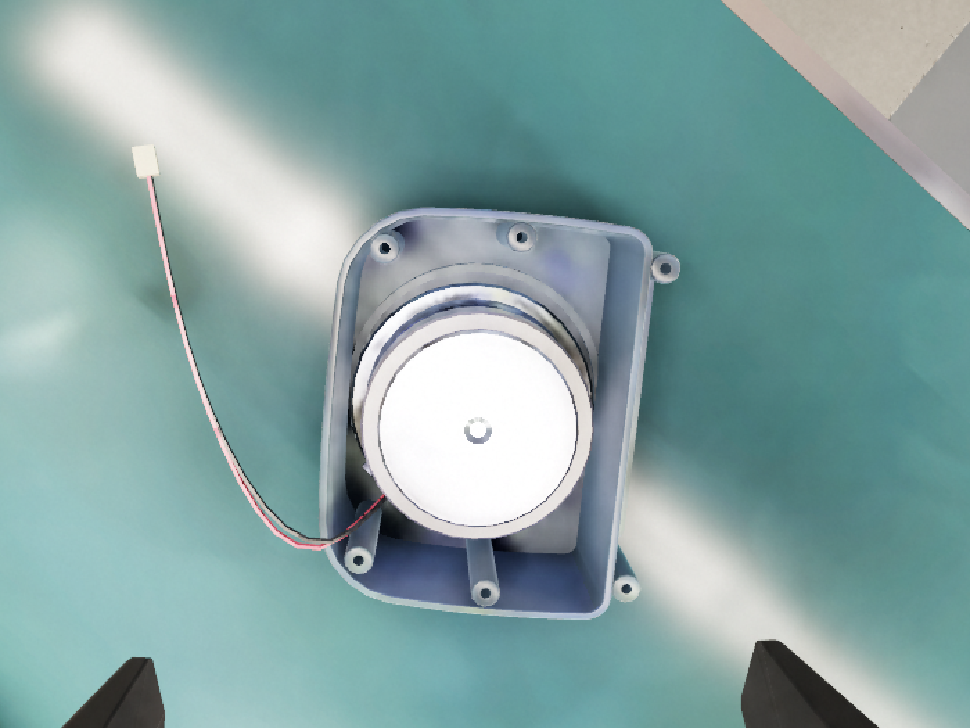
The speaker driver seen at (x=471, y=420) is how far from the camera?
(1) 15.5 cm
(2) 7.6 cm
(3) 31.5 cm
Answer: (1) 15.5 cm
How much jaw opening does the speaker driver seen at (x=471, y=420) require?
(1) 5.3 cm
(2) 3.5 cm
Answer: (1) 5.3 cm
